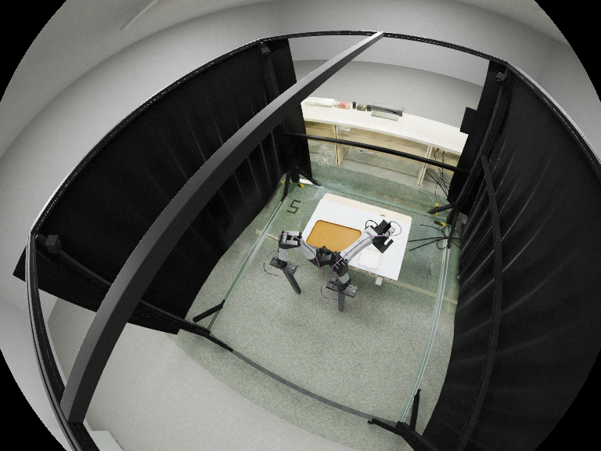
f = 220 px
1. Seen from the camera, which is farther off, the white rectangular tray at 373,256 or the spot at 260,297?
spot at 260,297
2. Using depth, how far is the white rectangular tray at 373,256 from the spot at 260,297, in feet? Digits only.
4.1
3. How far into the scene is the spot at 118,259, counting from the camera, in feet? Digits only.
3.7
